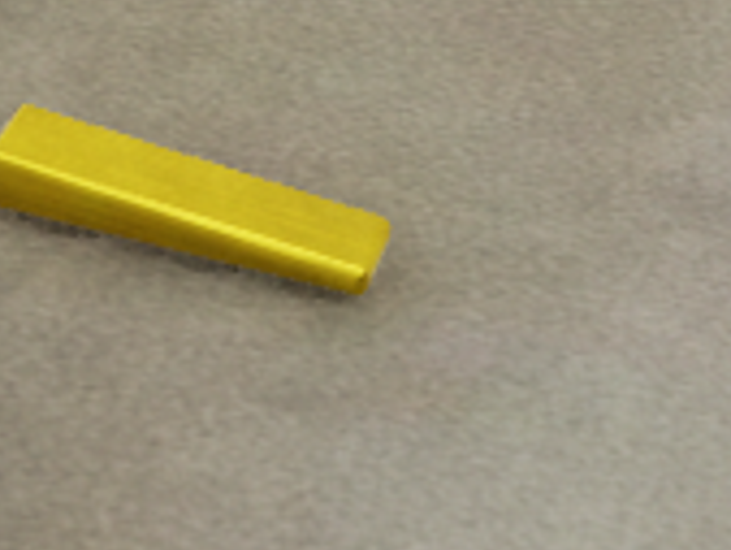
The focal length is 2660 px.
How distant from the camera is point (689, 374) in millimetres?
421

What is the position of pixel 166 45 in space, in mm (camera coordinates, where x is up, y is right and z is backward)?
(42, -36, -483)

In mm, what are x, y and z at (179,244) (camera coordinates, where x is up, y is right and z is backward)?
(5, -30, -427)

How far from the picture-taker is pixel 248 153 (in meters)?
0.457

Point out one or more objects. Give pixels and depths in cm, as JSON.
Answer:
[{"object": "yellow block", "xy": [317, 253], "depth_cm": 42.3}]

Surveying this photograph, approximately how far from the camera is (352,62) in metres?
0.485

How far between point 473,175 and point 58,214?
7.5cm

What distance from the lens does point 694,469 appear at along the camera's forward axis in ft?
1.319

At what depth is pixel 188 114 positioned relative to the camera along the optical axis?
465mm

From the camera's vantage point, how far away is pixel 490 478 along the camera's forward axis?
0.395 m

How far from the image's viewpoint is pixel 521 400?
41.1cm

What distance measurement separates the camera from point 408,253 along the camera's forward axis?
1.440ft
